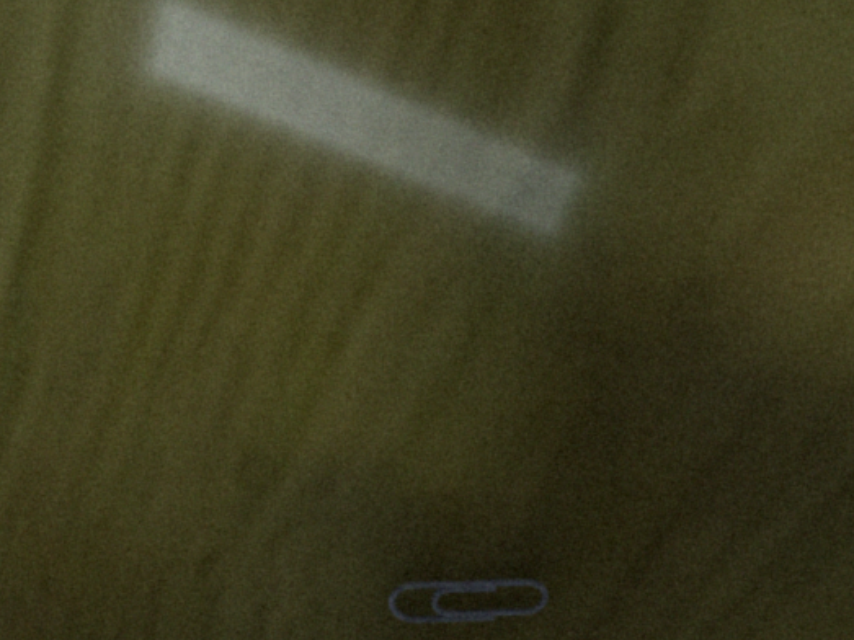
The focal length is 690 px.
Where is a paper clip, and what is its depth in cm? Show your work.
Position in the image: (477, 583)
Edge pixels: (388, 602), (548, 598)
Span in pixels = √((548 - 388)² + (602 - 598)²) = 160 px
True span ≈ 2.8 cm
Depth = focal length · true span / span in pixels = 690 · 2.8 / 160 = 12.1 cm
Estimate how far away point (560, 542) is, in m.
0.120
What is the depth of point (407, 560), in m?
0.122
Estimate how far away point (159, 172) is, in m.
0.094
